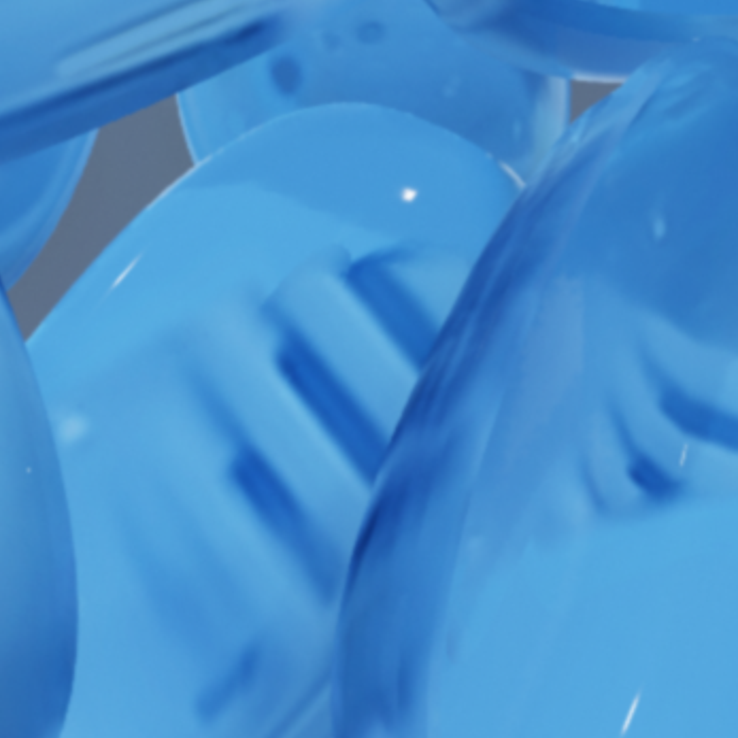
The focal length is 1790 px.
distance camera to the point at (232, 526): 185 mm.
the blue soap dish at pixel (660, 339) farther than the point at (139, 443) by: 38 mm.
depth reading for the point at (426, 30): 248 mm.
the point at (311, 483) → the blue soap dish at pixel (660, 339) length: 60 mm.
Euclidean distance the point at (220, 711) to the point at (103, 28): 82 mm.
